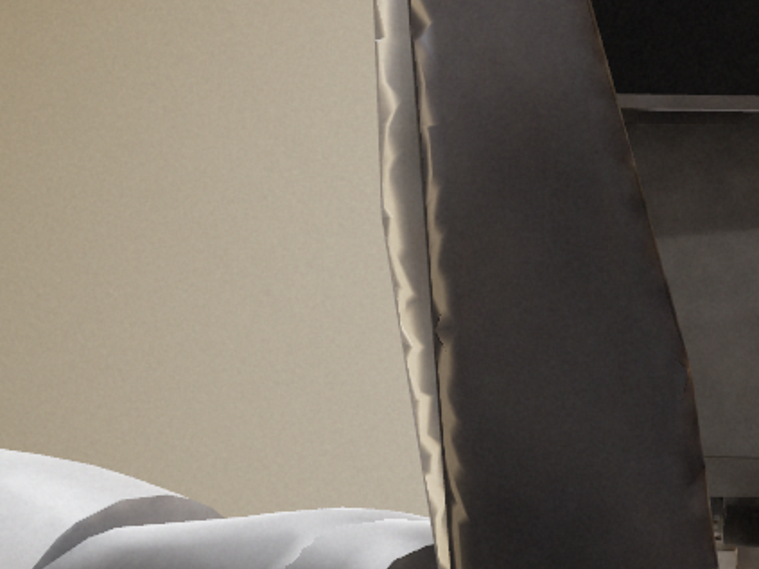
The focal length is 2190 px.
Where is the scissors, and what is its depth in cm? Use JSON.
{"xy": [478, 196], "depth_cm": 11.2}
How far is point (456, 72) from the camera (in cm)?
11.1
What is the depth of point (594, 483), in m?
0.11
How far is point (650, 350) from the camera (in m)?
0.11
